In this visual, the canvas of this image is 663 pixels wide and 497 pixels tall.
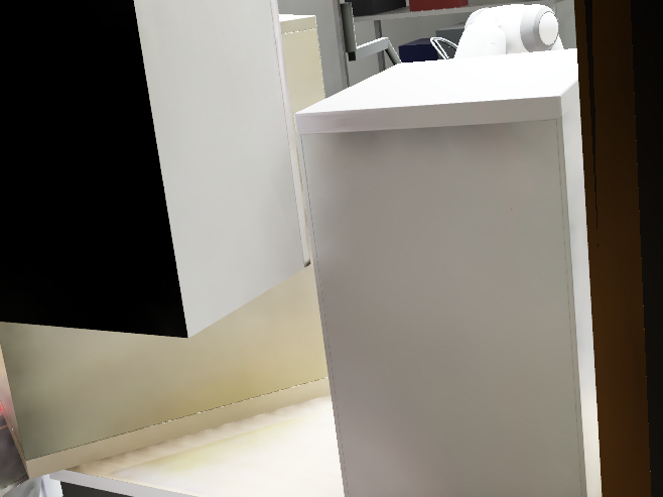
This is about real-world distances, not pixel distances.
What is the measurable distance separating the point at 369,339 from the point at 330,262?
12.7cm

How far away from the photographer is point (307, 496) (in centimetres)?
191.6

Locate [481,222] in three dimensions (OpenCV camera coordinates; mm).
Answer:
(204, -36, 1531)

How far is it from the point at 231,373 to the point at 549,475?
815 mm

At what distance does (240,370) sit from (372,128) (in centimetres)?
84.0

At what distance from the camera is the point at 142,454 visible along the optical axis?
2160mm

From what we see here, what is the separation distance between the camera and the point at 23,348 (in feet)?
6.74

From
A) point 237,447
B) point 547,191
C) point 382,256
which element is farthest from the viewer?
point 237,447

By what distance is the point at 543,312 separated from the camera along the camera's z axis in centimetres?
153.6

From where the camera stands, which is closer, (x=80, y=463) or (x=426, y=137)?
(x=426, y=137)

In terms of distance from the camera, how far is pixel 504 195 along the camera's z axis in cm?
150.8

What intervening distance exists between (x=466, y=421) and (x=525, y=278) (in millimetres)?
243

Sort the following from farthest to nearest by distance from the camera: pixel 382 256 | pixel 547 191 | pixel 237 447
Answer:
pixel 237 447, pixel 382 256, pixel 547 191

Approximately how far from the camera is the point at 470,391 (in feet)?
5.29

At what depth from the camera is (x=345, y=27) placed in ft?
9.88

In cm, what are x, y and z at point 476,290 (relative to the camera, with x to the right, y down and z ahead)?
(20.1, 5.9, 156.3)

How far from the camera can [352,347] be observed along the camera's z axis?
1.66 metres

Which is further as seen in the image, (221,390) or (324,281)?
(221,390)

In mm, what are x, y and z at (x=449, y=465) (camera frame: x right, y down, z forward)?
(176, 322, 1660)

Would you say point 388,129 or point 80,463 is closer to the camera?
point 388,129

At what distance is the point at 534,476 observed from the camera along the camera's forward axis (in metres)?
1.61

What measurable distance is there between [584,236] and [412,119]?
0.992ft

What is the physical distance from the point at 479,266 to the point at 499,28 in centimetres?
99.6
